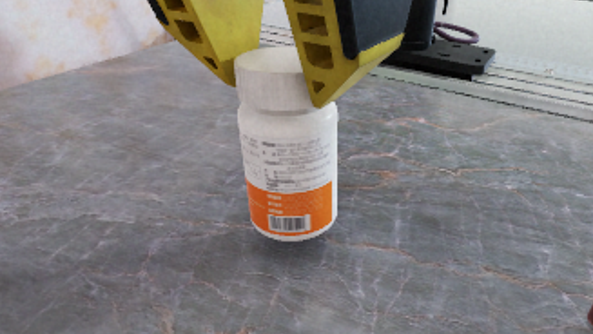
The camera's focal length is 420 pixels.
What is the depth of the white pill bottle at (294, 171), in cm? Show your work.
True span ≈ 4.1 cm
Opposite edges: (245, 171), (336, 171)
Span in pixels = 336 - 245 = 91 px
Distance from the camera = focal length × true span / span in pixels = 420 × 4.1 / 91 = 18.9 cm
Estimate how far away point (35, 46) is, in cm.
44.0
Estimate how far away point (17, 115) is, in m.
0.33
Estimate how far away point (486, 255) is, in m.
0.22
